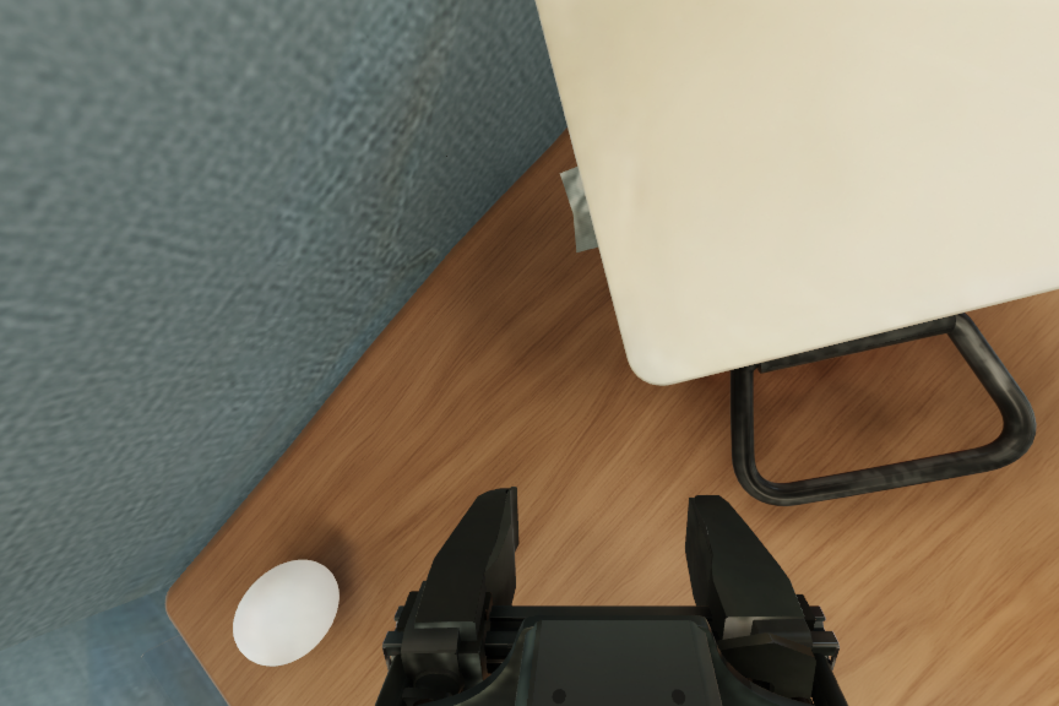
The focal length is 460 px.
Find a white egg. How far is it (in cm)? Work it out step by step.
Location: (286, 635)
Endpoints: (256, 582), (317, 643)
Apparent size = sqrt((317 - 256)**2 + (643 - 582)**2) = 86 px
Actual size ~ 4.1 cm
Distance = focal length * actual size / apparent size = 460 * 4.1 / 86 = 21.9 cm
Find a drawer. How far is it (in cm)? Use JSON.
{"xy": [987, 360], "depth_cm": 15.4}
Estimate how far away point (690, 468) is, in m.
0.21
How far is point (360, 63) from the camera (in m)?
0.15
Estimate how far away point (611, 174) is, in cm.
12.7
